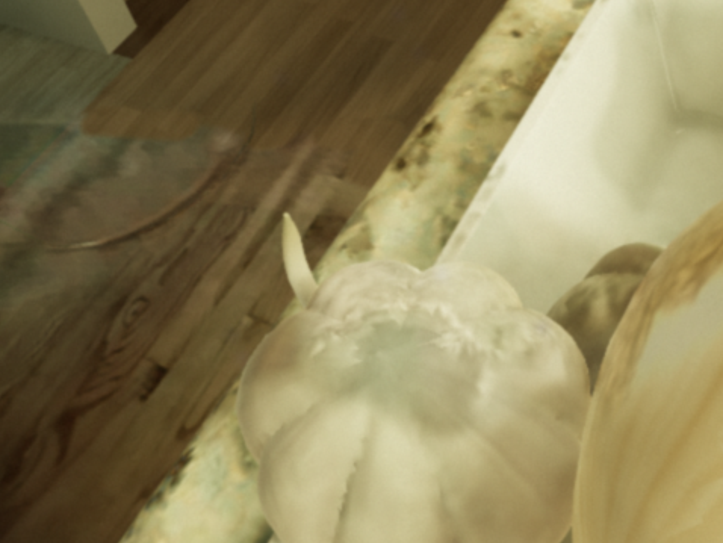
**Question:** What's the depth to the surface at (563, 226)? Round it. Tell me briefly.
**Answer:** That's 18 centimetres.

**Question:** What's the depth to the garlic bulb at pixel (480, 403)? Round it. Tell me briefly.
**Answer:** That's 10 centimetres.

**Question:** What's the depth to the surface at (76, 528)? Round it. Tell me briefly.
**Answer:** That's 119 centimetres.

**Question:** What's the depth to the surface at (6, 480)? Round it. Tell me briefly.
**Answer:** That's 126 centimetres.

